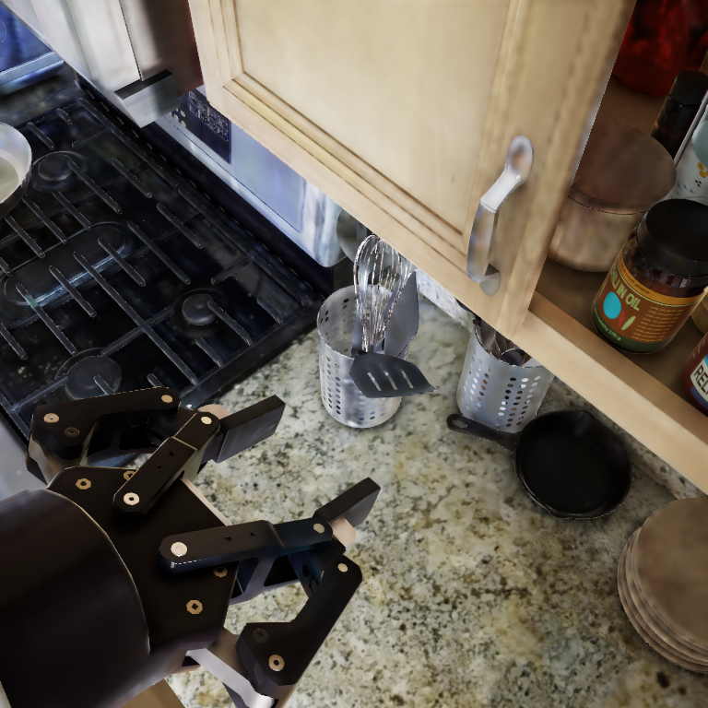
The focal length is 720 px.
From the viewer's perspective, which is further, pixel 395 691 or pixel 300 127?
pixel 395 691

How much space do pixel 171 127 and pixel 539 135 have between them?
36.44 inches

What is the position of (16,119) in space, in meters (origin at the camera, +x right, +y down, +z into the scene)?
(-0.645, -0.448, 1.375)

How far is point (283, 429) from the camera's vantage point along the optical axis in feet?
3.361

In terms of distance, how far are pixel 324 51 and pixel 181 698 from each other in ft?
2.363

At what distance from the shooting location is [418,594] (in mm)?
899

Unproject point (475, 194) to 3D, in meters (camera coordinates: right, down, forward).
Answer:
(0.074, -0.097, 0.441)

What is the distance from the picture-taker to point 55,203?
129.3 cm

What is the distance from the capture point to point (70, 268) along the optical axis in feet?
3.880

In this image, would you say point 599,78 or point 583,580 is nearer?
point 599,78

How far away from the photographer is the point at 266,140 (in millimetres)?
590

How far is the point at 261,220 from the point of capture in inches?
45.29

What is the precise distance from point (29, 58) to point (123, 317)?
62.5 cm

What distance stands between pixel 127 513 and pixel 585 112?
0.892ft

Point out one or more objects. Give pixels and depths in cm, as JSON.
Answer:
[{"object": "gas stove", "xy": [135, 333], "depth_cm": 108.3}, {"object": "silver wire whisk", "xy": [382, 332], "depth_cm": 93.1}]

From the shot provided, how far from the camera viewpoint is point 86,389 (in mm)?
1062

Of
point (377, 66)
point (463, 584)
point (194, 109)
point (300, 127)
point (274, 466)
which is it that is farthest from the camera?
point (194, 109)

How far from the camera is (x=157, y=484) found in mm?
257
